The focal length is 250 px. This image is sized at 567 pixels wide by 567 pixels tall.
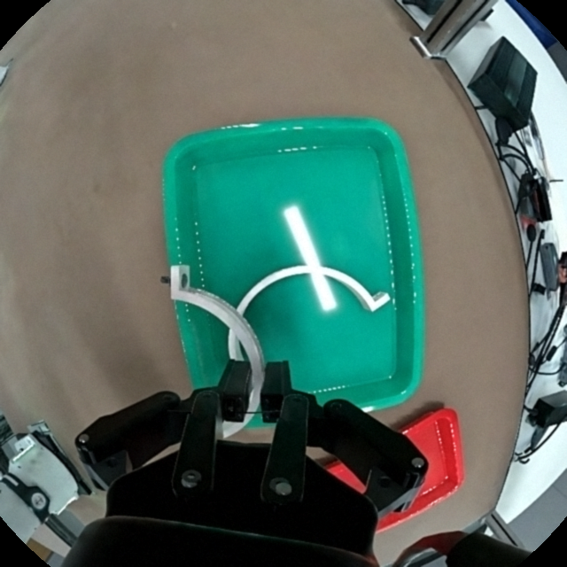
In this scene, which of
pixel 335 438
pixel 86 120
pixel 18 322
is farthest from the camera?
pixel 18 322

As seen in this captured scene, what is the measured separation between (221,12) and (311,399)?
20.80 inches

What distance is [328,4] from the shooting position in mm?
234

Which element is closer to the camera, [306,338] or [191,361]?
[191,361]

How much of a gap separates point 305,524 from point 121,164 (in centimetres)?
37.4

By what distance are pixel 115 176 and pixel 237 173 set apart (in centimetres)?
16.9

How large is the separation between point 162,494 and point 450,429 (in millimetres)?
386

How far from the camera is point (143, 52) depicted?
23.7 cm

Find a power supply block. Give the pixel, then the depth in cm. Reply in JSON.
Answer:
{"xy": [494, 94], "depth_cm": 22.0}

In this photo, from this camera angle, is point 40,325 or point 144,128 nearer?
point 144,128

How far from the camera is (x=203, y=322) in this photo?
26.5cm

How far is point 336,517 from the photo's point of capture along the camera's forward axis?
0.047 metres

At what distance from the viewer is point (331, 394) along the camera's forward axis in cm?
27.7

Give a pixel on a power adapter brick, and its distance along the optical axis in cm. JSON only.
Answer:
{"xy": [544, 401], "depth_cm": 29.2}

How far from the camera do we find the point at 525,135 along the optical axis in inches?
10.19

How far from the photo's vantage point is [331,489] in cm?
5.8

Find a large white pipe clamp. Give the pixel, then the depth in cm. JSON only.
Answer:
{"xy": [376, 302], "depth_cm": 25.0}

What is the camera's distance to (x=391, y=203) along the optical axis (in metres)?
0.256

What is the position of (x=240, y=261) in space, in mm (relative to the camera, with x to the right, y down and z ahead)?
(-46, -23, 269)

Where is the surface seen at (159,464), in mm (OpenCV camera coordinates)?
(-42, 61, 62)
